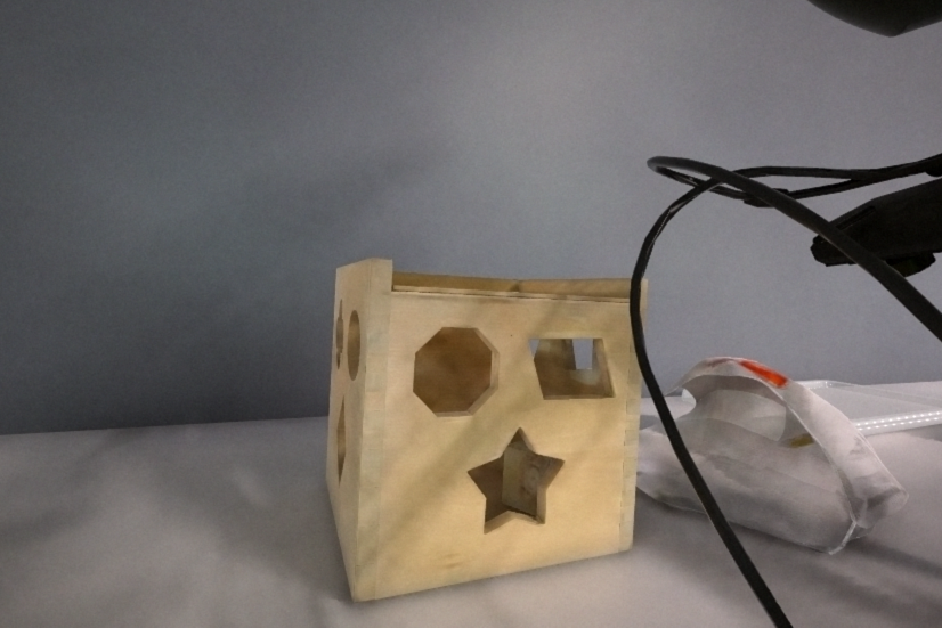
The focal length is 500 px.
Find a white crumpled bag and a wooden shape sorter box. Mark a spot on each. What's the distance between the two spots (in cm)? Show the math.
White crumpled bag: pixel (776, 488), depth ~ 34.2 cm
Wooden shape sorter box: pixel (396, 343), depth ~ 20.5 cm
Difference across the image ~ 25.8 cm
Depth difference = 34.2 - 20.5 = 13.7 cm
Straight-line distance = sqrt(difference across the image**2 + depth difference**2) = sqrt(25.8**2 + 13.7**2) = 29.2 cm
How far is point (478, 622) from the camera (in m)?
0.196
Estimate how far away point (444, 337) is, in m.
0.350
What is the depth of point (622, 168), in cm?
63.6
